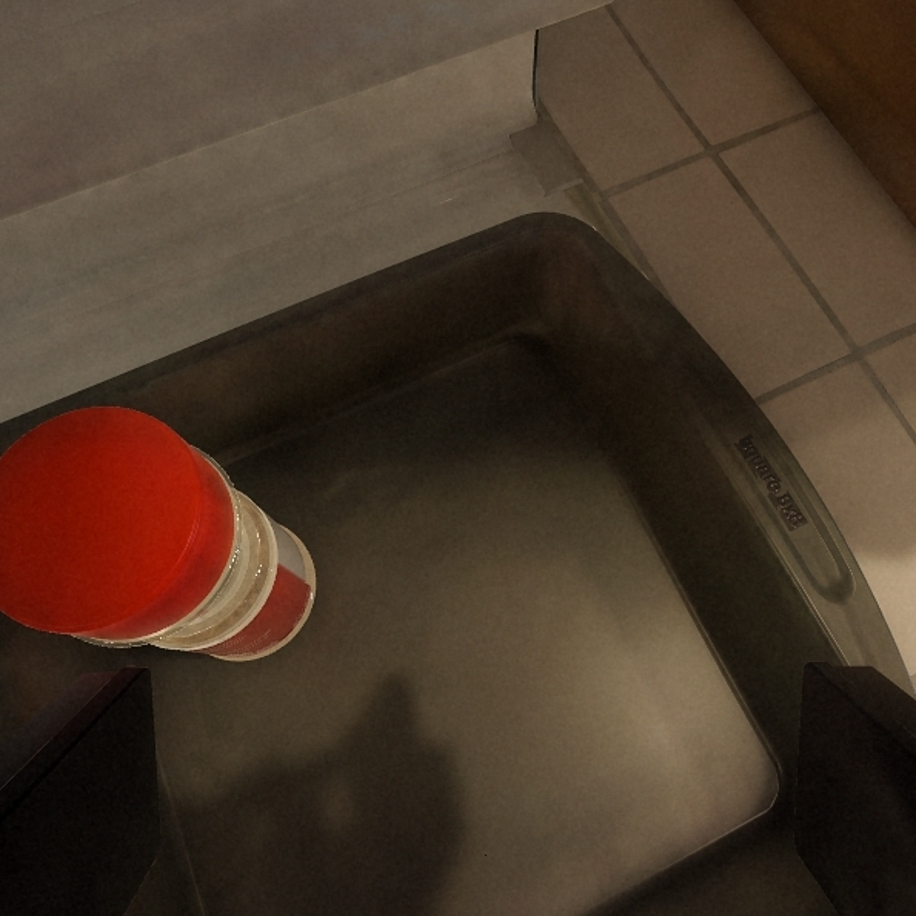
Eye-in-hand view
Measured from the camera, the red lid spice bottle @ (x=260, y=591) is 7.3in away.
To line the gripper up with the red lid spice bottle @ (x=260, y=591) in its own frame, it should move 2.1in to the left and 0.8in down.
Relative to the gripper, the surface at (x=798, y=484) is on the right.
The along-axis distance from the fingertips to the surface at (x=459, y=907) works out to 4.5in.
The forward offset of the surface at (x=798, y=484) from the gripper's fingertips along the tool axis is 4.9in.
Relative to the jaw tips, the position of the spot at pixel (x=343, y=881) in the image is lower.
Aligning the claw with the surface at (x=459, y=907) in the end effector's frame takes 0.1in to the left and 4.7in down.
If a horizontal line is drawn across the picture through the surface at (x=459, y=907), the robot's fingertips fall above it.
